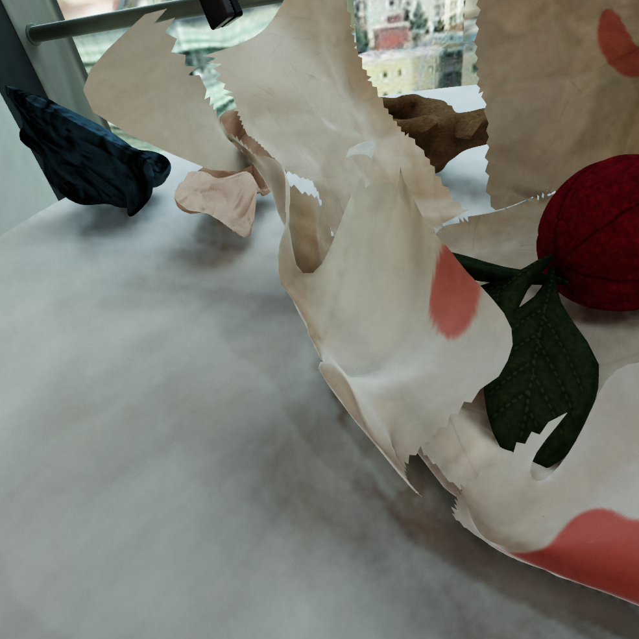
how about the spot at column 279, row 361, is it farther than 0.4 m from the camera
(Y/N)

N

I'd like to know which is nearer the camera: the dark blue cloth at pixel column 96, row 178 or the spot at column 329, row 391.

Looks like the spot at column 329, row 391.

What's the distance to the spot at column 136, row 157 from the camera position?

The spot at column 136, row 157 sits about 0.397 m away.

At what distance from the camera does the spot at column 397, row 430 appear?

Close to 0.145 m.

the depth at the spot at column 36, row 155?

The spot at column 36, row 155 sits about 1.200 m away.

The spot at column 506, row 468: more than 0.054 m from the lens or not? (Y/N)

Y

